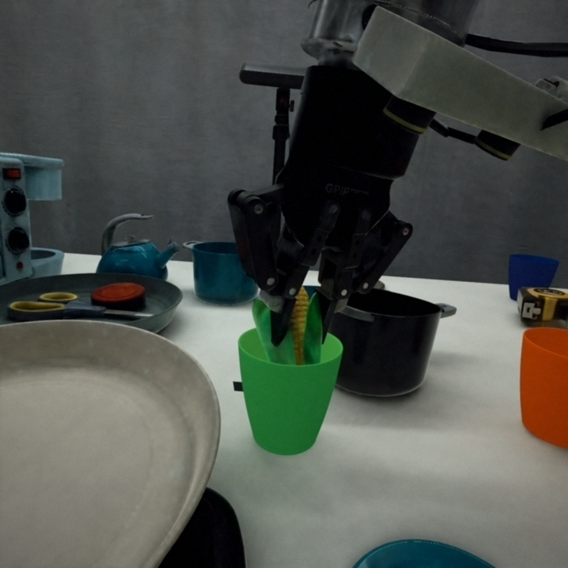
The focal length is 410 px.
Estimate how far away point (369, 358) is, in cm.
36.8
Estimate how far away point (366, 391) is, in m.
0.379
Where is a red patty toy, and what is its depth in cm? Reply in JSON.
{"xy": [118, 297], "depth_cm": 55.3}
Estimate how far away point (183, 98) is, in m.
1.108
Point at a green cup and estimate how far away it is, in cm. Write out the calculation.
Position in the image: (291, 412)
Edges: (242, 389), (331, 396)
Apparent span = √((331 − 242)² + (396 − 389)²) = 89 px
Physical span ≈ 6.4 cm
Distance = focal length × physical span / apparent span = 410 × 6.4 / 89 = 29.5 cm
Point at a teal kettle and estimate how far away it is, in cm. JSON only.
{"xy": [131, 263], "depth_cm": 65.9}
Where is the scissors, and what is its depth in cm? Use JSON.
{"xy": [41, 310], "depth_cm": 51.1}
